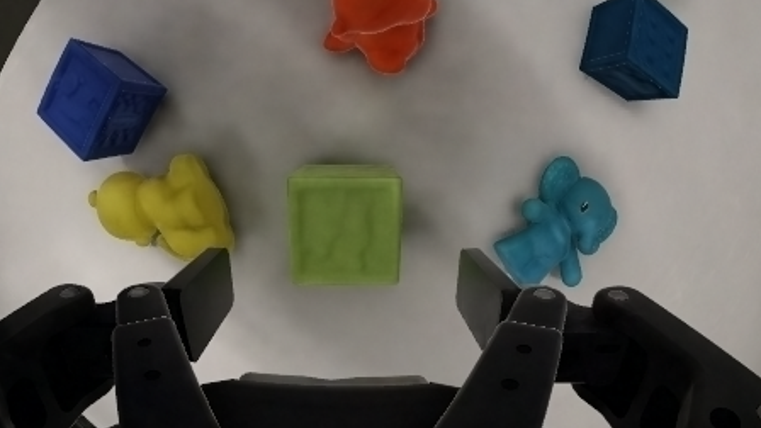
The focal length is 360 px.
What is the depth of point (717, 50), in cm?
20.3
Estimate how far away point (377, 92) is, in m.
0.213
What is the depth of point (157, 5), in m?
0.203
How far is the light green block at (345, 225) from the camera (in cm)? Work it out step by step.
Actual size ≈ 5.3 cm
Edge pixels: (289, 225), (400, 225)
Apparent size = 400 - 289 = 111 px
Depth = focal length * actual size / apparent size = 360 * 5.3 / 111 = 17.2 cm
